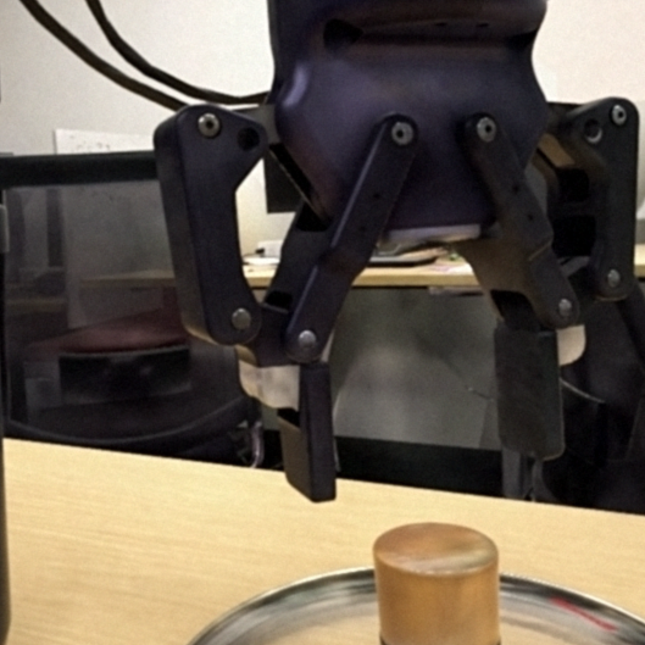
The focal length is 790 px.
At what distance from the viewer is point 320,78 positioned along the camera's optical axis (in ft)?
0.645

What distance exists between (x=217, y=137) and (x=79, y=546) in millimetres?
273

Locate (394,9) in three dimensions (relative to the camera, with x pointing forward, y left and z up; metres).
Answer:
(0.182, -0.017, 0.073)

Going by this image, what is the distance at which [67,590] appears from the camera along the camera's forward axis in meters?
0.342

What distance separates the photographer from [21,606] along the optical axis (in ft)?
1.078

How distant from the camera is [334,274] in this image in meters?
0.201

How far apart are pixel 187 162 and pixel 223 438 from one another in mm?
1582

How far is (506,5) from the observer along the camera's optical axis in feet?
0.618

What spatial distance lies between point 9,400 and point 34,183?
19.02 inches

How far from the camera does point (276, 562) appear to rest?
36.5 centimetres

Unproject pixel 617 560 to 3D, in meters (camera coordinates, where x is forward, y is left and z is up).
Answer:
(0.362, -0.127, -0.102)

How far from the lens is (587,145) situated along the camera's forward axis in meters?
0.231

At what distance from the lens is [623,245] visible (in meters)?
0.239

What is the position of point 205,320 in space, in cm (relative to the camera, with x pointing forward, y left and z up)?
(18.9, 2.9, 0.1)

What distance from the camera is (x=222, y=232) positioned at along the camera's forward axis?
7.36 inches
